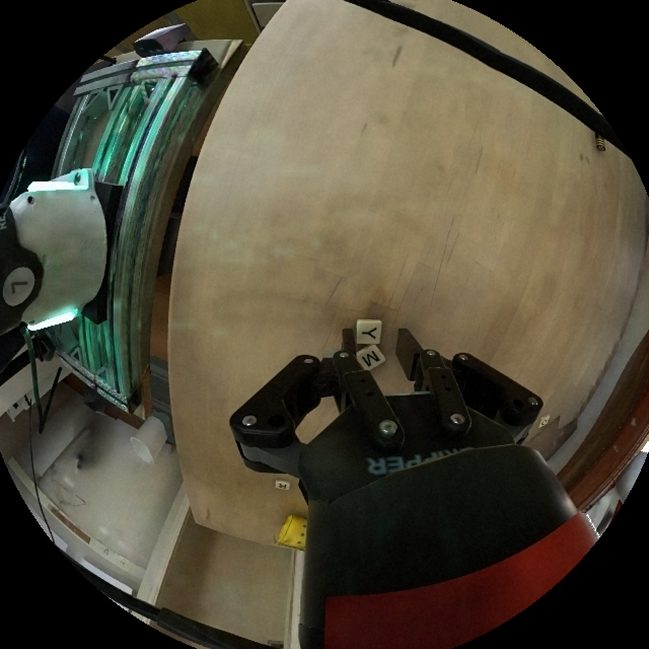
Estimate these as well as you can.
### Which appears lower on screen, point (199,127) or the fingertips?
The fingertips are lower in the photo.

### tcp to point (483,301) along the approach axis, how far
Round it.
Approximately 0.02m.

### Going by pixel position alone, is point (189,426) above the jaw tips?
No.

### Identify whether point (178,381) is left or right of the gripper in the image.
Left, that's it.

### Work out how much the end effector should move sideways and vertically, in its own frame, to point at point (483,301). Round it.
Move 0.10m to the right and 0.03m up.

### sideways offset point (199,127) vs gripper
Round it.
Just about 0.19m to the left.

